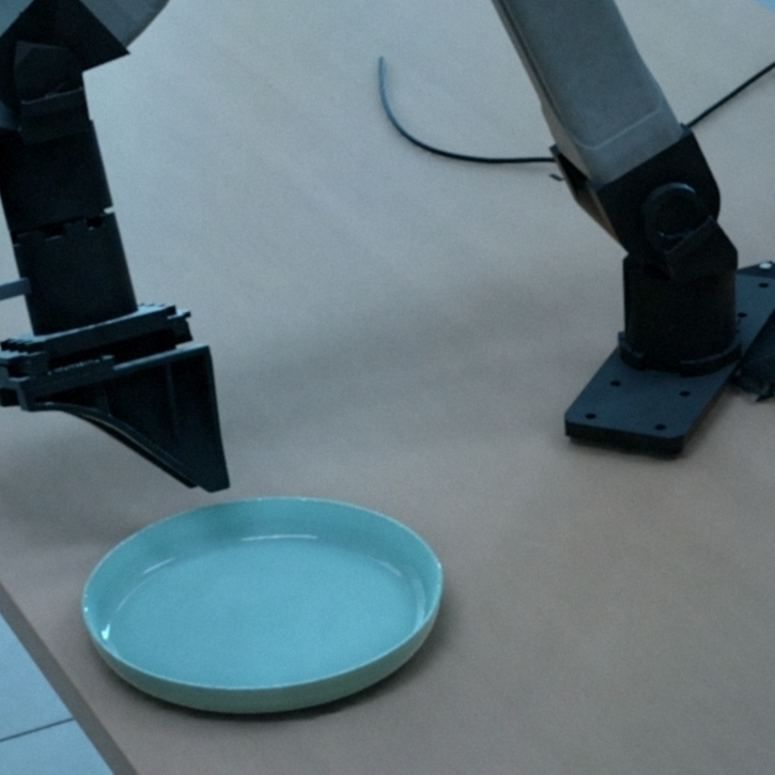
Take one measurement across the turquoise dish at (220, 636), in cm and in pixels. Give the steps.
Physical span ≈ 18.1 cm
Opposite edges: (82, 605), (439, 605)
Span in pixels = 439 - 82 = 357 px
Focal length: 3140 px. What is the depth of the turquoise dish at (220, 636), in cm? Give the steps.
Depth = focal length × physical span / span in pixels = 3140 × 18.1 / 357 = 159.2 cm
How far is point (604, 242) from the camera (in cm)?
195.5
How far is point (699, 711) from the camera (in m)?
1.49
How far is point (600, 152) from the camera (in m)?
1.68
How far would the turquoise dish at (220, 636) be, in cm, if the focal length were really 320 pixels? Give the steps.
Depth = focal length × physical span / span in pixels = 320 × 18.1 / 357 = 16.2 cm
